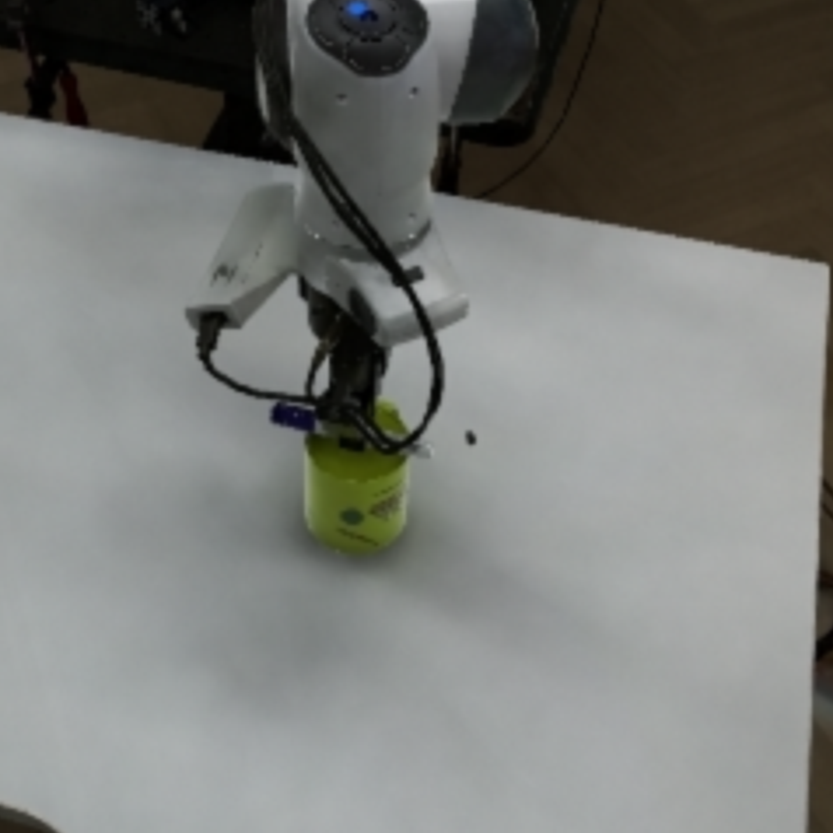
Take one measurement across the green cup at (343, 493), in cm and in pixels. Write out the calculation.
Real size ≈ 8.1 cm
Edge pixels: (305, 493), (405, 493)
Size in pixels = 405 - 305 = 100 px
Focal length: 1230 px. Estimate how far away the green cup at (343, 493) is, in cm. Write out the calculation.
Distance from the camera = focal length · real size / size in pixels = 1230 · 8.1 / 100 = 99.6 cm
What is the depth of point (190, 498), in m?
1.056
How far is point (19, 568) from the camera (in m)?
1.007
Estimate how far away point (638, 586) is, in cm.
101.2
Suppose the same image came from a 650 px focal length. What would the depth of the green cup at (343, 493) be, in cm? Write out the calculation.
Distance from the camera = focal length · real size / size in pixels = 650 · 8.1 / 100 = 52.6 cm
